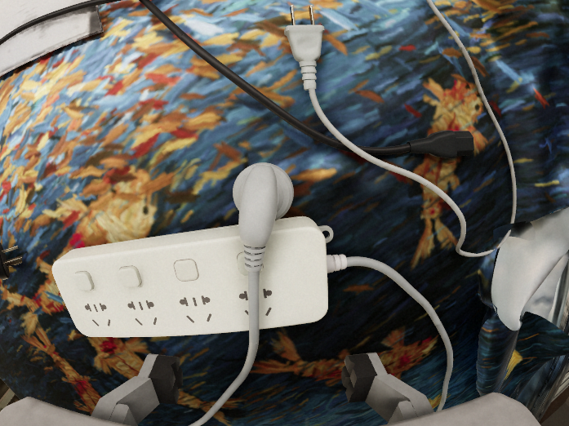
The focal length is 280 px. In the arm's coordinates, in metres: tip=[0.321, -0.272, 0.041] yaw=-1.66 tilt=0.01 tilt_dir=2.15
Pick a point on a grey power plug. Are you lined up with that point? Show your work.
Grey power plug: pixel (254, 203)
Spot straight below the gripper: (261, 295)
Error right in the image ≈ -0.004 m
Error up in the image ≈ 0.066 m
Image right, in the arm's axes = (cos(yaw), sin(yaw)) = (cos(-1.66), sin(-1.66)) = (-0.089, -0.996)
Image up, in the arm's axes = (-sin(yaw), cos(yaw)) = (0.996, -0.089)
Move = error right × image right + error up × image up = -0.004 × (-0.089, -0.996) + 0.066 × (0.996, -0.089) = (0.066, -0.002) m
Goal = tip + move = (0.321, -0.272) + (0.066, -0.002) = (0.387, -0.274) m
Length of the move = √(0.066² + (-0.002)²) = 0.066 m
Lined up (within 0.02 m)? 0.066 ≥ 0.02, so no
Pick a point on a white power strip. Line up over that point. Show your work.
White power strip: pixel (182, 294)
Spot straight below the gripper: (261, 295)
Error right in the image ≈ -0.053 m
Error up in the image ≈ 0.000 m
Image right, in the arm's axes = (cos(yaw), sin(yaw)) = (cos(-1.66), sin(-1.66)) = (-0.089, -0.996)
Image up, in the arm's axes = (-sin(yaw), cos(yaw)) = (0.996, -0.089)
Move = error right × image right + error up × image up = -0.053 × (-0.089, -0.996) + 0.000 × (0.996, -0.089) = (0.005, 0.053) m
Goal = tip + move = (0.321, -0.272) + (0.005, 0.053) = (0.326, -0.219) m
Length of the move = √(0.005² + 0.053²) = 0.053 m
Already lined up (within 0.02 m)? 0.053 ≥ 0.02, so no
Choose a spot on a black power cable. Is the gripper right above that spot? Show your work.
Black power cable: pixel (215, 63)
Spot straight below the gripper: (261, 295)
Error right in the image ≈ -0.027 m
Error up in the image ≈ 0.147 m
Image right, in the arm's axes = (cos(yaw), sin(yaw)) = (cos(-1.66), sin(-1.66)) = (-0.089, -0.996)
Image up, in the arm's axes = (-sin(yaw), cos(yaw)) = (0.996, -0.089)
Move = error right × image right + error up × image up = -0.027 × (-0.089, -0.996) + 0.147 × (0.996, -0.089) = (0.149, 0.014) m
Goal = tip + move = (0.321, -0.272) + (0.149, 0.014) = (0.470, -0.258) m
Length of the move = √(0.149² + 0.014²) = 0.150 m
Lined up (within 0.02 m)? 0.150 ≥ 0.02, so no
